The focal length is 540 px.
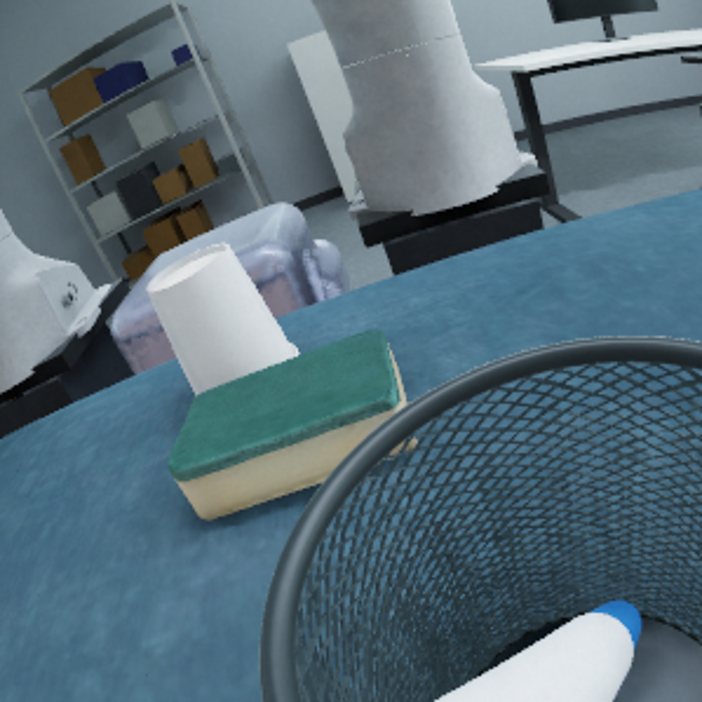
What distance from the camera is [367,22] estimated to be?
38.2 cm

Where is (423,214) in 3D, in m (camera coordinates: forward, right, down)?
(0.456, 0.061, -0.118)

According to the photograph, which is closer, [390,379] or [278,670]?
[278,670]

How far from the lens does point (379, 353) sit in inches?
9.65

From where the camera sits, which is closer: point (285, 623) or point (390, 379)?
point (285, 623)

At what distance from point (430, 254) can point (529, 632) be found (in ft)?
1.208

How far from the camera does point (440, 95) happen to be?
0.409 m

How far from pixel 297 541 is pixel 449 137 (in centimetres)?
41.4

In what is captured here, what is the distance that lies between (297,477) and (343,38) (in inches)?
14.21

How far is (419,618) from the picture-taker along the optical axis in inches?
4.09

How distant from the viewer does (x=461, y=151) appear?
0.428 metres

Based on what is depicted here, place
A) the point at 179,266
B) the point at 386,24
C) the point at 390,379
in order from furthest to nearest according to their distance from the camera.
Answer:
the point at 386,24 → the point at 179,266 → the point at 390,379

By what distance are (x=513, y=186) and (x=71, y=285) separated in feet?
1.683

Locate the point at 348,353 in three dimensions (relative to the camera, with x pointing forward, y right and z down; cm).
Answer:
(25.7, -0.1, 0.1)

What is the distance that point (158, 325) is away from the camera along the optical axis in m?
0.497

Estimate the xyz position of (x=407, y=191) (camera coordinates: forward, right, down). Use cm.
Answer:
(45.1, 4.6, -13.7)

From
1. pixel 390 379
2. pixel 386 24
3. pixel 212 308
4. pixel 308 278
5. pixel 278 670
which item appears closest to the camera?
pixel 278 670

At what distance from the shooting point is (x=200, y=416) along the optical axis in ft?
0.843

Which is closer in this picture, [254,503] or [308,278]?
[254,503]

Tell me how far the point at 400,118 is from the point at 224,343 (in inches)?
9.88

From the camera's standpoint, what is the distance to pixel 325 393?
231 millimetres

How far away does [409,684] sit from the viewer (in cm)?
10.1
